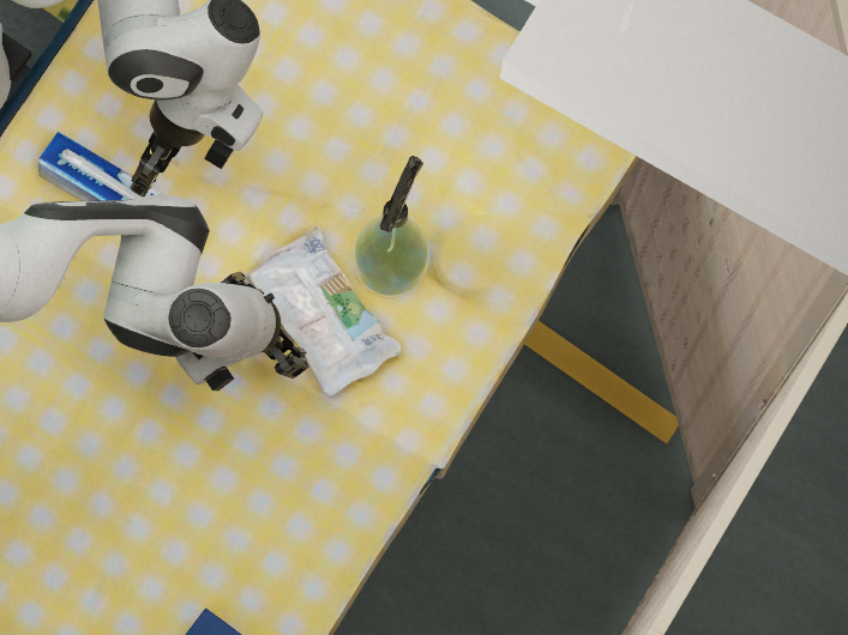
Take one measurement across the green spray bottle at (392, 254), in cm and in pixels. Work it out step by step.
Physical span ≈ 9.5 cm
Endpoints: (353, 254), (429, 254)
Apparent span = 429 − 353 = 76 px
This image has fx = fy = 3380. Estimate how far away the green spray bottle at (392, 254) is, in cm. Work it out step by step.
Depth = focal length × physical span ÷ apparent span = 3380 × 9.5 ÷ 76 = 422.5 cm
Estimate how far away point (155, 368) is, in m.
4.318
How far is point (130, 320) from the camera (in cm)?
395.1
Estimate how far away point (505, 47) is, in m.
4.405
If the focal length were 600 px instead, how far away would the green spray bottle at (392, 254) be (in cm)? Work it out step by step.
Depth = focal length × physical span ÷ apparent span = 600 × 9.5 ÷ 76 = 75.0 cm
